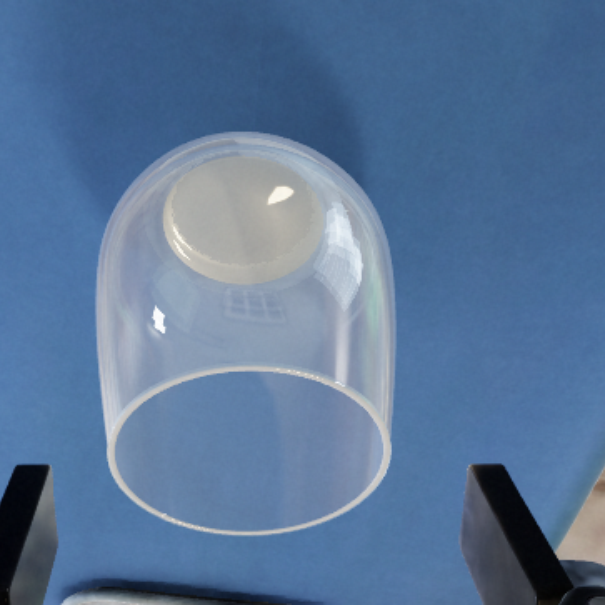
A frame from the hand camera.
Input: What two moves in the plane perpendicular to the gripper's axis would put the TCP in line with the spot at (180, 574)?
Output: left by 3.1 cm / down by 20.6 cm
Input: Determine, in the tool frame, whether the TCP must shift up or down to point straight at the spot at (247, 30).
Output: up
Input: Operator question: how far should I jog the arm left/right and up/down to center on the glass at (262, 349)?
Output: right by 0.1 cm / up by 2.5 cm
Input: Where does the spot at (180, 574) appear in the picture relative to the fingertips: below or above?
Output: below
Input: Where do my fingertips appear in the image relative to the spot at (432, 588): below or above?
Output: above
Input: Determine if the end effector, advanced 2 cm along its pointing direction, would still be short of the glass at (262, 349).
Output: no
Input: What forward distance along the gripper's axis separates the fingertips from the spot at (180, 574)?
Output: 19.9 cm
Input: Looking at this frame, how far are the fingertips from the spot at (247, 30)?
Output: 12.6 cm
